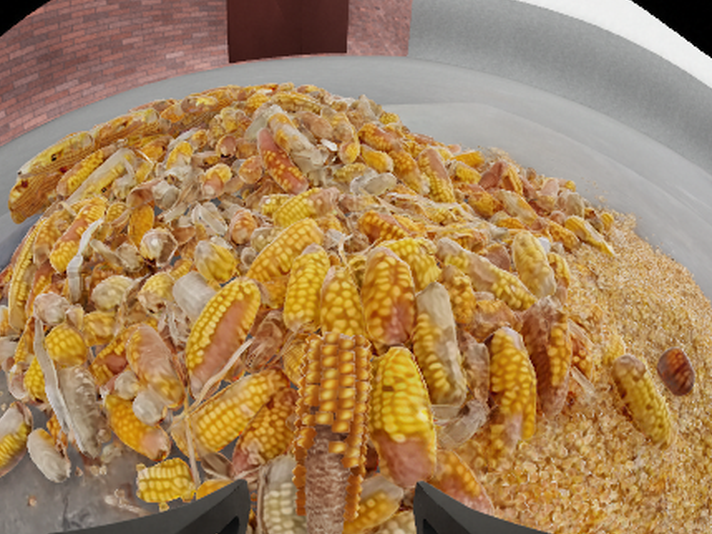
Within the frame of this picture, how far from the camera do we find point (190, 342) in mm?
197

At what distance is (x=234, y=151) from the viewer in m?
0.44

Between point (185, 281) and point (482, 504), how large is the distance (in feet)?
0.89

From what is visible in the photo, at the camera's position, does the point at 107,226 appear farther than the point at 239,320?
Yes

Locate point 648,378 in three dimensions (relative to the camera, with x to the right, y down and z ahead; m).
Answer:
(0.236, 0.087, 0.170)

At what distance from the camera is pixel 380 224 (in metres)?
0.29

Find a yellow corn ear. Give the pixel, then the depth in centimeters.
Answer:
[392,373], 16.0 centimeters

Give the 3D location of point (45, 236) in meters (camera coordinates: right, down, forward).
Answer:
(-0.318, -0.034, 0.218)

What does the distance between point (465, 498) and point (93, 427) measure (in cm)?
25.1

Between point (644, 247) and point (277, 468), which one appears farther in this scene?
point (644, 247)

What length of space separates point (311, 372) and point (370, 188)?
28.1 cm

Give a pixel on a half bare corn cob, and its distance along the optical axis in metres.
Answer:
(443, 360), 0.185 metres

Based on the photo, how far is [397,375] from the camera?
161 millimetres

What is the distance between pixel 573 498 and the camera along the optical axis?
5.85 inches

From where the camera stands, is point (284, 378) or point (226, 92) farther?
point (226, 92)

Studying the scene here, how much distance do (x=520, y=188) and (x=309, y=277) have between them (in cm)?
39.7

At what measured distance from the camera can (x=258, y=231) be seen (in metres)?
0.29

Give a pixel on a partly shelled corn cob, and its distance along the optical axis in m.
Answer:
(321, 498), 0.125 m

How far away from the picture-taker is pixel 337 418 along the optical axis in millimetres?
134

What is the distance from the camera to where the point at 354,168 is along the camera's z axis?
412mm

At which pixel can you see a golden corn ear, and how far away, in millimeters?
(508, 378), 181 millimeters
